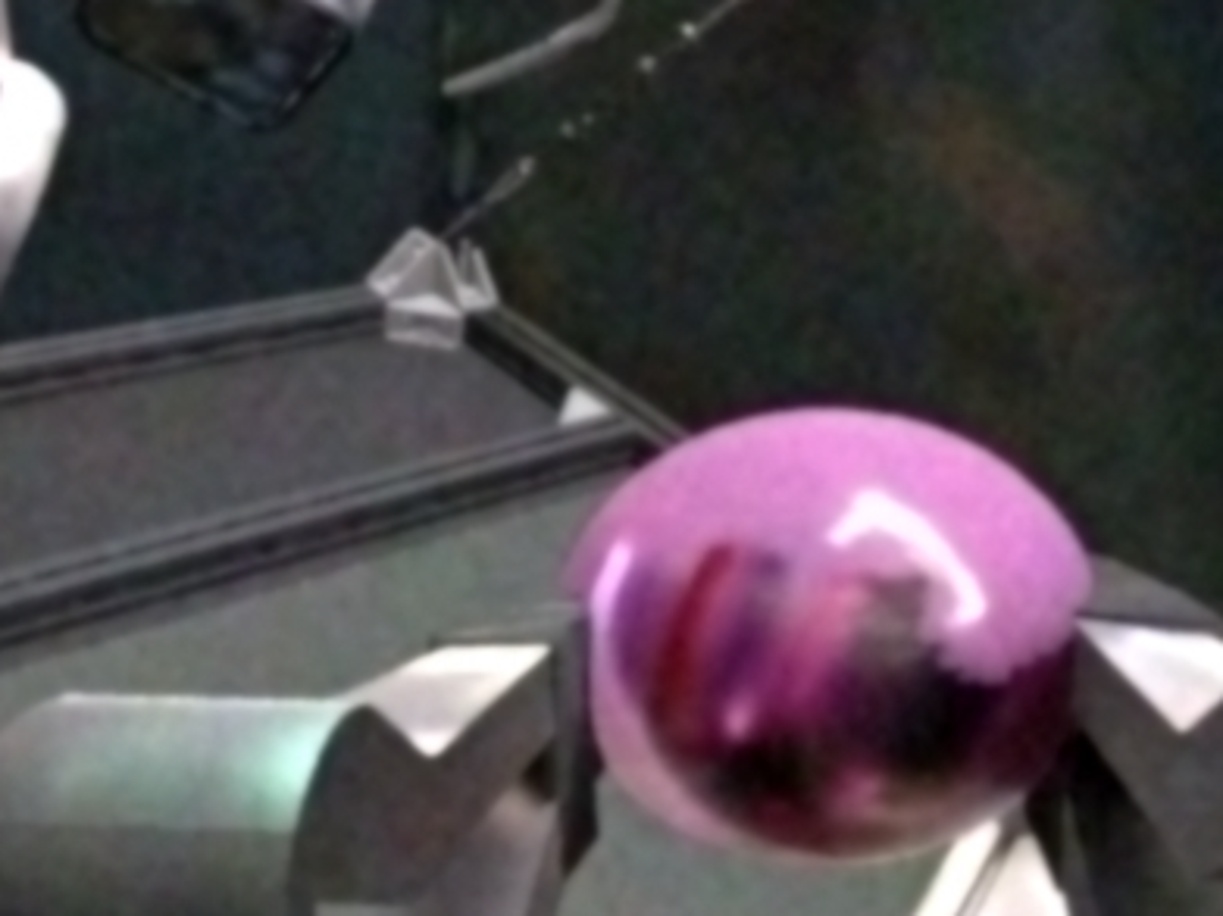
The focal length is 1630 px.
A grasp on the purple egg-shaped toy at x=914, y=673 requires a jaw opening of about 44 millimetres.
The distance from the camera to the purple egg-shaped toy at x=914, y=673 comes out to 122 millimetres.
